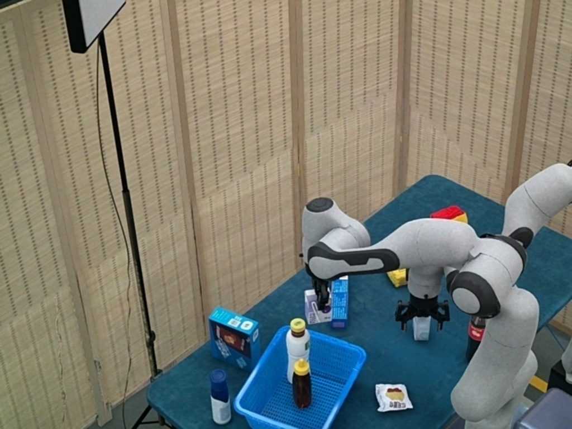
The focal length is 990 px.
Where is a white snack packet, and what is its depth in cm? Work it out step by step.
Location: (389, 394)
Edges: (377, 398), (407, 395)
Span in the image = √((407 − 377)² + (398 − 395)²) = 30 px
True span ≈ 8.6 cm
Distance = focal length × true span / span in the image = 990 × 8.6 / 30 = 283.8 cm
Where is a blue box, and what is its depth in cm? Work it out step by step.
Location: (228, 347)
Edges: (209, 329), (260, 349)
Span in the image = √((260 − 209)² + (349 − 329)²) = 55 px
True span ≈ 15.8 cm
Distance = focal length × true span / span in the image = 990 × 15.8 / 55 = 284.4 cm
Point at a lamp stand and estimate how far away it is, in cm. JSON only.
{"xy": [82, 20], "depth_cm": 239.7}
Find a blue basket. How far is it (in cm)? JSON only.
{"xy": [279, 339], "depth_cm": 284.1}
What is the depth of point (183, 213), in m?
3.452
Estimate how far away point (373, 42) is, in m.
3.602
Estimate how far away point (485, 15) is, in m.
3.410
